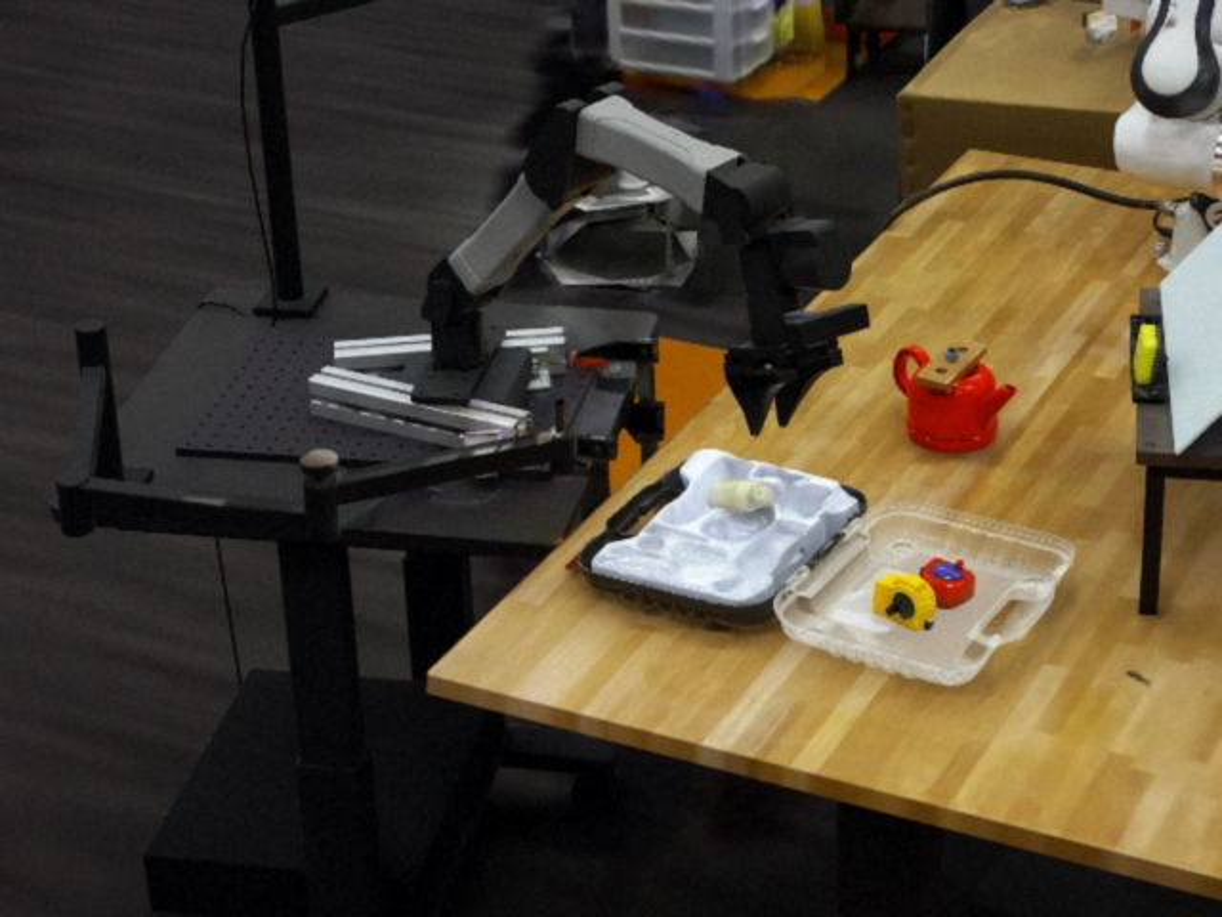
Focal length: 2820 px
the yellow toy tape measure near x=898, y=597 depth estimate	9.5 feet.
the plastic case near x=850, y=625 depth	9.6 feet.
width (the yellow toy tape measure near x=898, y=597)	0.2 feet.
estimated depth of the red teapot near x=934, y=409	10.6 feet.
